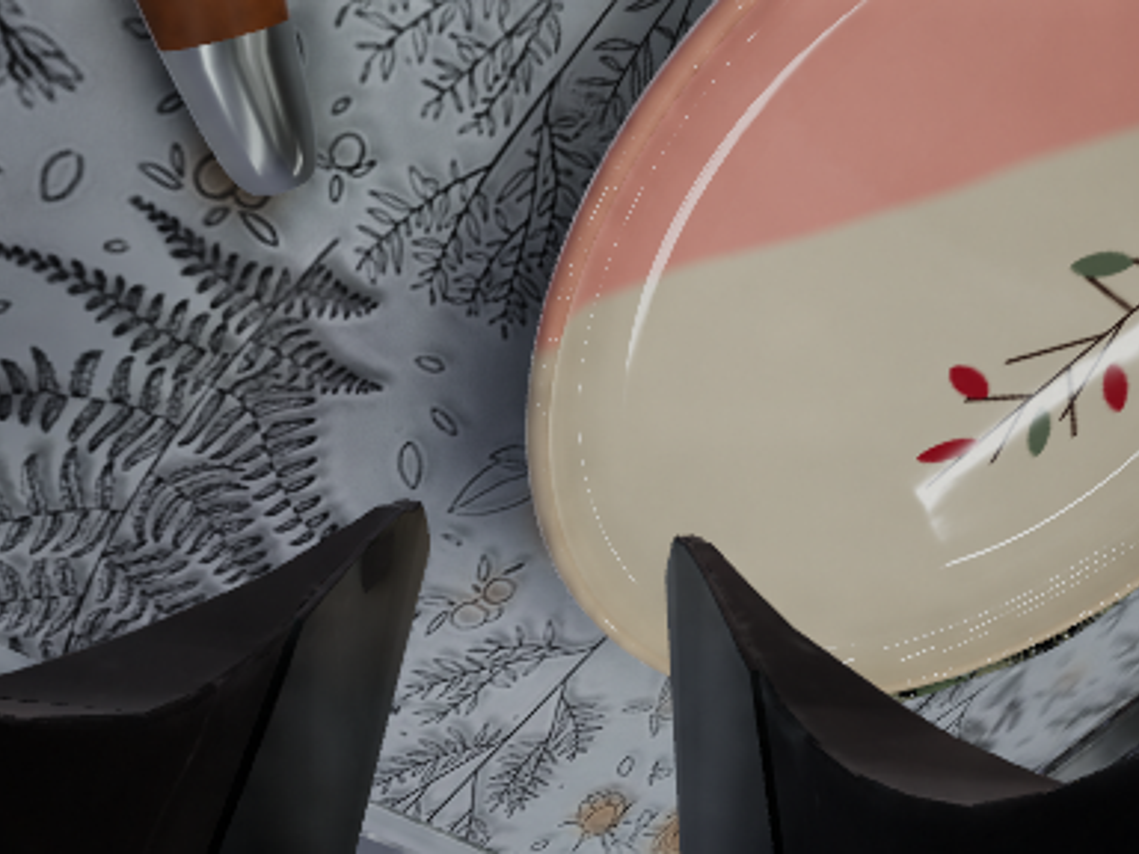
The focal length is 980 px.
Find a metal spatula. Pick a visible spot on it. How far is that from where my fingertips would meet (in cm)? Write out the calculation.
Where the fingertips would meet: pixel (546, 506), depth ≈ 14.2 cm
Metal spatula: pixel (218, 48), depth ≈ 16.0 cm
Ahead = object depth - fingertip depth = 16.0 - 14.2 = 1.8 cm
Right of the fingertips ≈ -5.5 cm
Down from the fingertips ≈ -7.4 cm
Total distance = sqrt(ahead^2 + right^2 + down^2) = sqrt(1.8^2 + (-5.5)^2 + (-7.4)^2) = 9.4 cm
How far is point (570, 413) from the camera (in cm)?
18.5
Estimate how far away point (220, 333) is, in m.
0.201
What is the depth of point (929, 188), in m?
0.182
